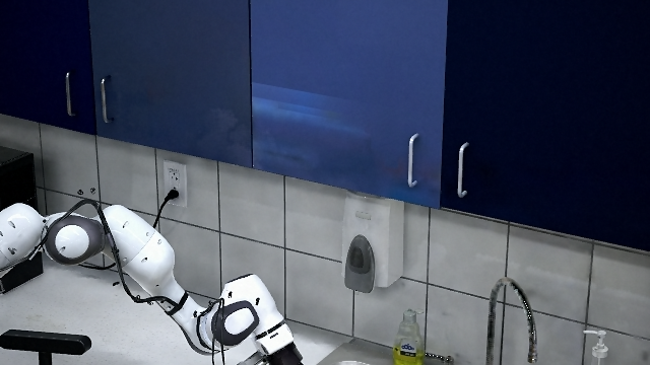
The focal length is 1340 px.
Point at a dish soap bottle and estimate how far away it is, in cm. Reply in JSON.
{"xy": [413, 349], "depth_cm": 318.7}
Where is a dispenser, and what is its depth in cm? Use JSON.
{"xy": [361, 265], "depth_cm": 316.6}
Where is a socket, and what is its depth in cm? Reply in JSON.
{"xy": [173, 179], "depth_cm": 352.6}
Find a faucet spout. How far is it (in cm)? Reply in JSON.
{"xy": [500, 284], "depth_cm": 298.7}
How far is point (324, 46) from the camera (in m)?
2.72
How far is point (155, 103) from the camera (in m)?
3.00
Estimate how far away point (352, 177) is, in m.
2.78
